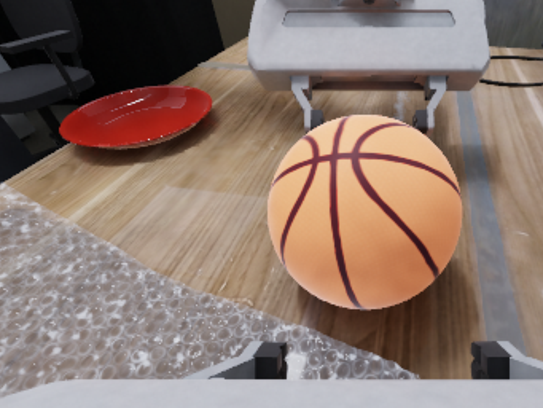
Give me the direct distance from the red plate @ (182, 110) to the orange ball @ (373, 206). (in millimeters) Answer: approx. 400 mm
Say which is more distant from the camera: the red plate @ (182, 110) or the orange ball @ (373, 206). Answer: the red plate
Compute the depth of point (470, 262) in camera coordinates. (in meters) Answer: approx. 0.210 m
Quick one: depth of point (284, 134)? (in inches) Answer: approx. 15.8 in
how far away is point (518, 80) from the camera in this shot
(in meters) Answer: approx. 0.431 m
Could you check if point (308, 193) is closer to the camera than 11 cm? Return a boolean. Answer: false
